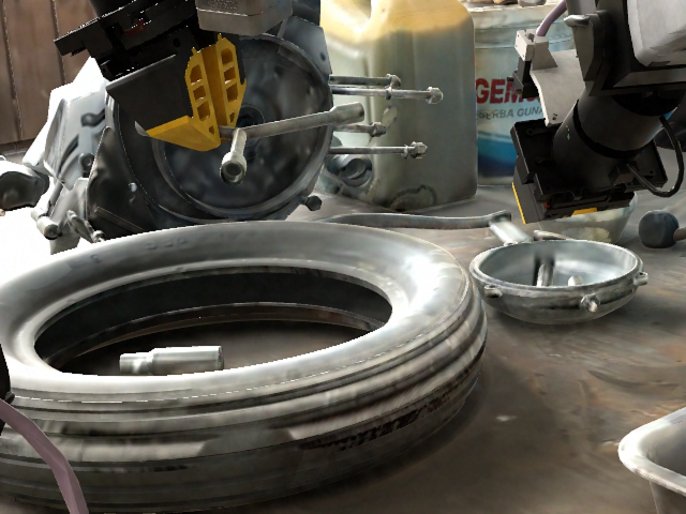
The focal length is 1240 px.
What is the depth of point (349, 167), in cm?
130.7
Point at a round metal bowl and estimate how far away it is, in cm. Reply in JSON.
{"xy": [507, 277], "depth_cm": 106.6}
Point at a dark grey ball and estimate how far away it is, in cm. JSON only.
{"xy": [667, 236], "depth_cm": 114.7}
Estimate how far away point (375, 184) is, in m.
1.37
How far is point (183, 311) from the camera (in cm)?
99.8
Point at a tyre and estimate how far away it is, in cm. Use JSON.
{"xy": [445, 337], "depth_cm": 78.3}
